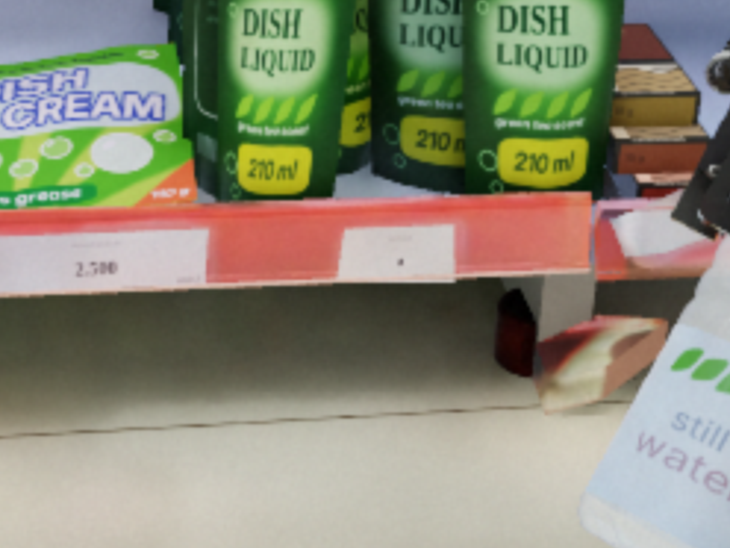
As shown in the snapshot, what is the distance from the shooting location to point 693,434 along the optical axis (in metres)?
0.755

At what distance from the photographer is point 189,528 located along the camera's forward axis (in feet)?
2.934

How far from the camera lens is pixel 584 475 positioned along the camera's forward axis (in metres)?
0.944

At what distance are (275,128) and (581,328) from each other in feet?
0.670

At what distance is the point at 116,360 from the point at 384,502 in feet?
0.598

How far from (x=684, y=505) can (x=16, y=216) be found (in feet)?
1.106

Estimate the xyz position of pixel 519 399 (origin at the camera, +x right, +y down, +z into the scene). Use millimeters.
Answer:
(81, 65, 1003)

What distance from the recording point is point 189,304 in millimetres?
1072

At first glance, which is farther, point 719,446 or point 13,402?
point 13,402

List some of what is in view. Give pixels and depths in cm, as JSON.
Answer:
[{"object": "green refill pouch", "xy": [286, 4], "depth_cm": 88.2}, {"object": "red shelf edge rail", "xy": [263, 231], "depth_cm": 91.3}, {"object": "green dish cream packet", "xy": [116, 128], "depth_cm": 94.1}]

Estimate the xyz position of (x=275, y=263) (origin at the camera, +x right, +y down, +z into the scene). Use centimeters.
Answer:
(-4.2, -0.5, 91.8)

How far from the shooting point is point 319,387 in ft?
3.295

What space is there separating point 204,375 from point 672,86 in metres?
0.283

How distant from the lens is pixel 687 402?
761 millimetres

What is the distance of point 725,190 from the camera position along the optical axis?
2.413ft

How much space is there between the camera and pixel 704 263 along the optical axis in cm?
94.5
